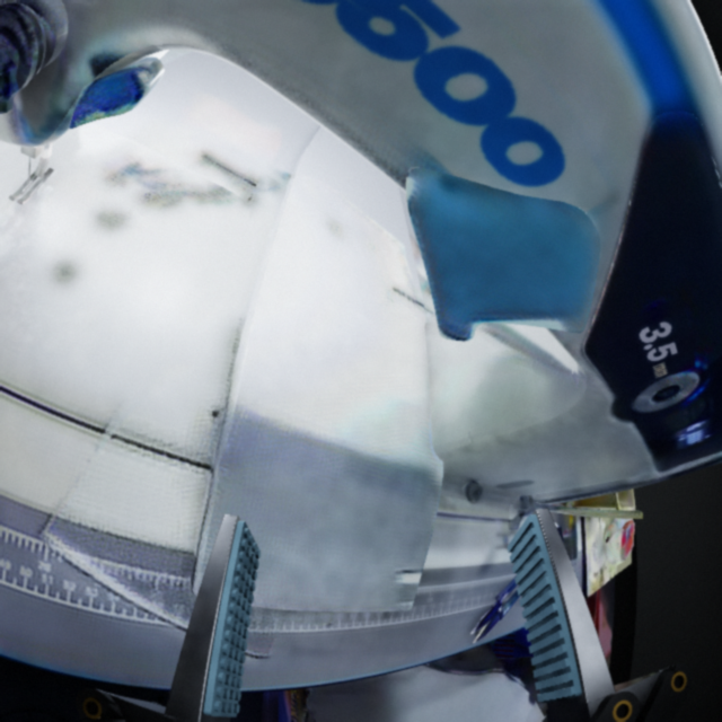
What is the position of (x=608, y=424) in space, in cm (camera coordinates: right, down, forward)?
(13.2, 3.4, 16.4)

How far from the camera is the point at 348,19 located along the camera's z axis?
0.046 metres

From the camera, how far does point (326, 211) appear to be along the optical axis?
0.890 feet

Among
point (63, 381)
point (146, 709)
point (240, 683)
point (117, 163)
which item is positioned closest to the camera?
point (146, 709)

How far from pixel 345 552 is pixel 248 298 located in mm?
156

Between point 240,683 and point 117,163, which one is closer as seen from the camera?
point 240,683

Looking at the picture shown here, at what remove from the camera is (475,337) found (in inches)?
9.55

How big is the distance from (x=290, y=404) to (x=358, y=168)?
25.6 cm

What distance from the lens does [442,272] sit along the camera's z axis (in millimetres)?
83

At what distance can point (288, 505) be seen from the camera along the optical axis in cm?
16.8

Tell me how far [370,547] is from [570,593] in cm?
12.9

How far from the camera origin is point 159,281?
17.6cm

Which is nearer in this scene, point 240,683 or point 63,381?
point 240,683

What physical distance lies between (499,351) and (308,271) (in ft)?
0.436

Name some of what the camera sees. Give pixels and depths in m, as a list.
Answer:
- blue thread snips [492,615]: 0.249 m

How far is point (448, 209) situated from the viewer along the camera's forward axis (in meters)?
0.076

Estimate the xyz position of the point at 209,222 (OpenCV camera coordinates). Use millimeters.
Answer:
(-97, -88, 209)

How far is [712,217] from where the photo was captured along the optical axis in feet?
0.205
